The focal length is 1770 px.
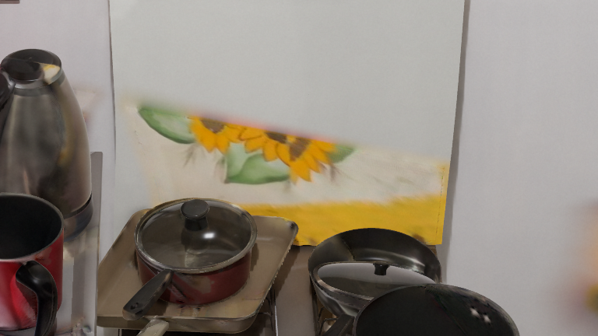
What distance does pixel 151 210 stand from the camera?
2.576 metres

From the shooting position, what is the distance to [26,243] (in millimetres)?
2466

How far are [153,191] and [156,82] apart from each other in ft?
0.593

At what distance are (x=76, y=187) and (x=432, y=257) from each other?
1.713 feet

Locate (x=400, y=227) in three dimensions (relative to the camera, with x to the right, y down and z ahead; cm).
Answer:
(15.5, 9.1, 270.2)

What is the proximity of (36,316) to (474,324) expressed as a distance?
588mm

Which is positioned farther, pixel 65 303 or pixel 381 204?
pixel 381 204

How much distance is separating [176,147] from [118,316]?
0.299m

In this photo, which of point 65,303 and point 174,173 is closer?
point 65,303

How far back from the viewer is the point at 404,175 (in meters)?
2.658

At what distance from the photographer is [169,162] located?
2.625 meters

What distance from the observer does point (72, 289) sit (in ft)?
8.089

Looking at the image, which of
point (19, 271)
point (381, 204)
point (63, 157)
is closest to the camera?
point (19, 271)

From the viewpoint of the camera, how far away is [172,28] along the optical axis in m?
2.519

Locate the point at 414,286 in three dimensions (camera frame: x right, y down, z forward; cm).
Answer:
(15.3, 15.7, 233.9)

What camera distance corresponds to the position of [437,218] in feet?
8.858

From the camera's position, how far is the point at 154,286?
95.11 inches
